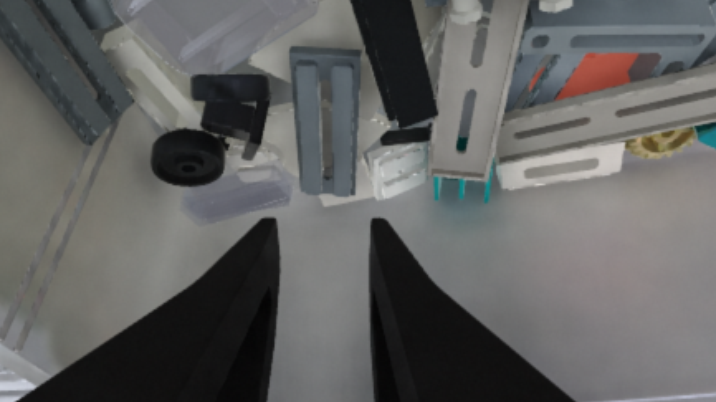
- direct distance the grey slotted bar located at [346, 78]–the grey slotted strip located at [665, 45]: 68 mm
- distance camera to the grey slotted strip located at [665, 45]: 115 mm
- farther of the grey slotted bar located at [346, 78] and the point at [7, 164]: the grey slotted bar located at [346, 78]
